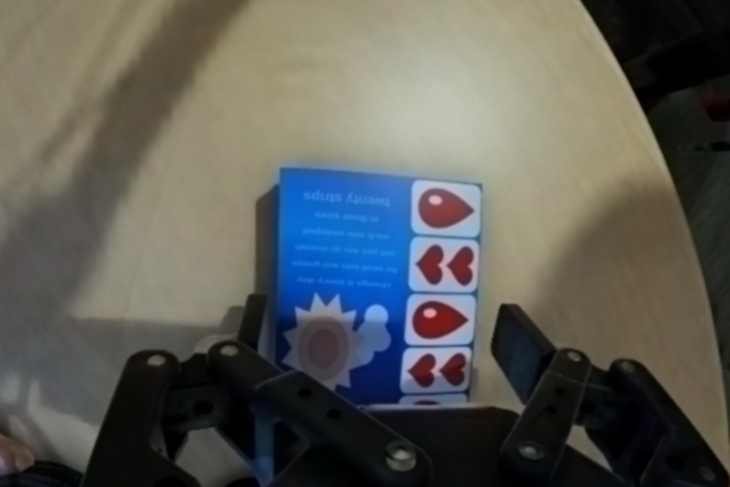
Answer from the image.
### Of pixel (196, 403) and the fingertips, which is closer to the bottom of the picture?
pixel (196, 403)

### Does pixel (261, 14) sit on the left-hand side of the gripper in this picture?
yes

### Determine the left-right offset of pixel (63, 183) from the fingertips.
13.9cm to the left

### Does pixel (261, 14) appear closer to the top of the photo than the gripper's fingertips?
yes

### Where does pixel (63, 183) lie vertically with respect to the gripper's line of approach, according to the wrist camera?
4.8cm up

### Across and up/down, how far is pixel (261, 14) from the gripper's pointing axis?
4.9cm to the left, 11.8cm up

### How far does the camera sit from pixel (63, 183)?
about 17.8cm

